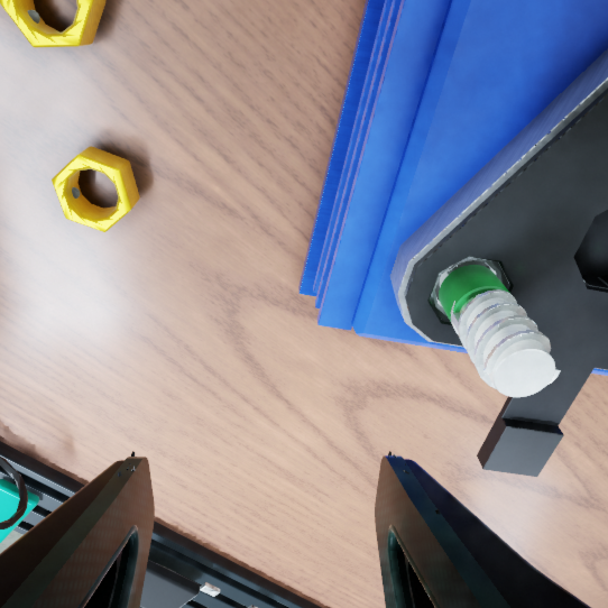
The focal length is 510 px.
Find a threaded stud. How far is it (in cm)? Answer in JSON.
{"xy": [504, 359], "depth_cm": 13.1}
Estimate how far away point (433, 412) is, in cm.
29.6
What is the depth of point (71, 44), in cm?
18.6
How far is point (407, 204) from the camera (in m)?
0.173
